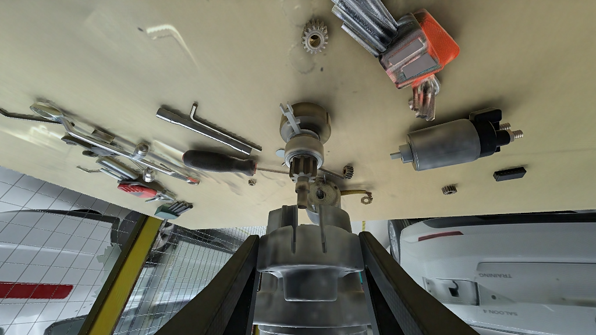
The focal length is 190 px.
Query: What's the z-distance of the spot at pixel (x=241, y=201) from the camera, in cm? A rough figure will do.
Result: About 47 centimeters.
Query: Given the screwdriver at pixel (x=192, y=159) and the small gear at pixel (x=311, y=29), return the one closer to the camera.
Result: The small gear is closest.
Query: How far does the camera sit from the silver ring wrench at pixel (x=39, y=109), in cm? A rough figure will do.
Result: That's 22 centimeters.
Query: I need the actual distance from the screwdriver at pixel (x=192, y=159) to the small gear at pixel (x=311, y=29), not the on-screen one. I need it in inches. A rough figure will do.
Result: Looks like 9 inches.
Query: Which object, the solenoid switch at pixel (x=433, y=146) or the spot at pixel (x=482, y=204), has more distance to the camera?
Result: Looks like the spot at pixel (x=482, y=204).
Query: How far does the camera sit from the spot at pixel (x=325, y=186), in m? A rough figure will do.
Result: Around 0.33 meters.
